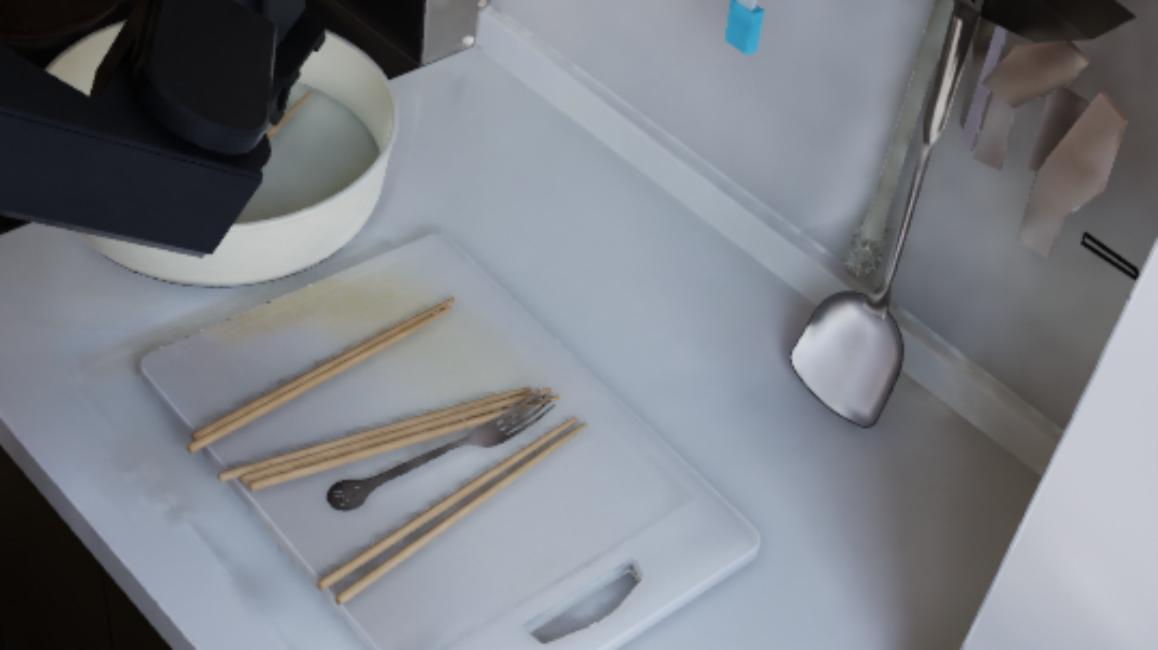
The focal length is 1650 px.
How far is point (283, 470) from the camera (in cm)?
115.7
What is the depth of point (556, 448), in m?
1.212
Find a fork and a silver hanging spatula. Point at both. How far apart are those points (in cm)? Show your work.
Fork: at (481, 437), depth: about 120.9 cm
Silver hanging spatula: at (859, 341), depth: about 128.6 cm
Difference across the image: about 29.5 cm
Depth difference = 128.6 - 120.9 = 7.7 cm
Total distance = sqrt(difference across the image^2 + depth difference^2) = sqrt(29.5^2 + 7.7^2) = 30.5 cm
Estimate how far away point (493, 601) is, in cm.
110.9
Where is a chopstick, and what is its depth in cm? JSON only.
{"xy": [515, 457], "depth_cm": 119.6}
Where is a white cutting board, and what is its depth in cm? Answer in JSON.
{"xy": [489, 580], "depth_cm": 112.1}
